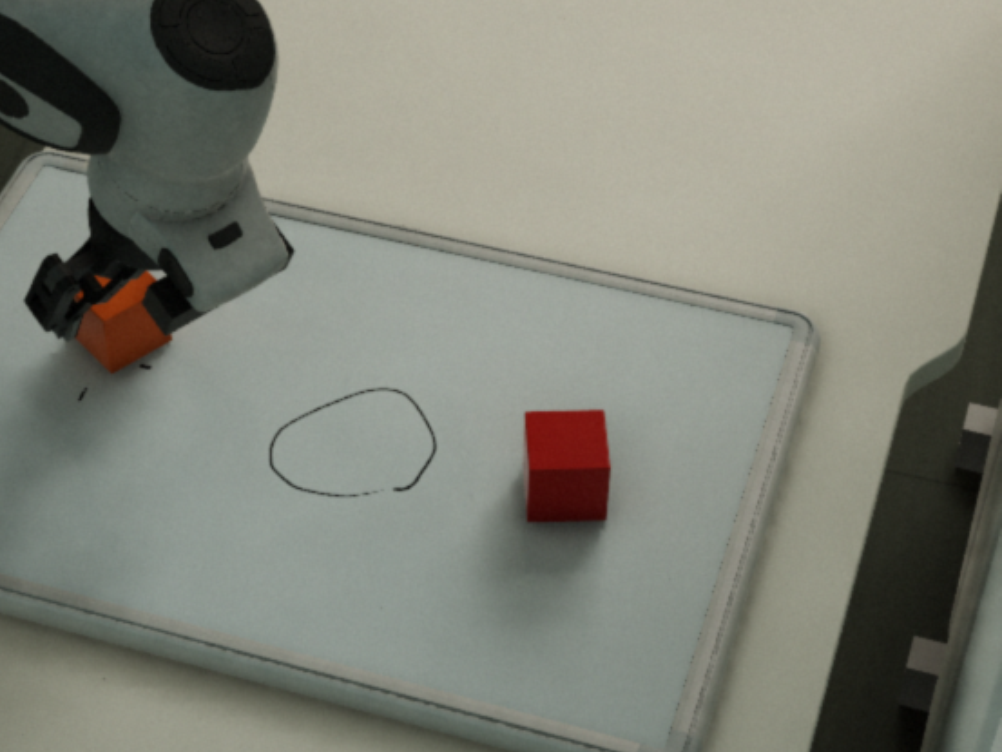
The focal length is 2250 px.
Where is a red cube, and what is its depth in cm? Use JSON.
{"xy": [562, 484], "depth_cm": 137.9}
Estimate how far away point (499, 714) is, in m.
1.306
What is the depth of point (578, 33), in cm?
176.6
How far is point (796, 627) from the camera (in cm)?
136.8
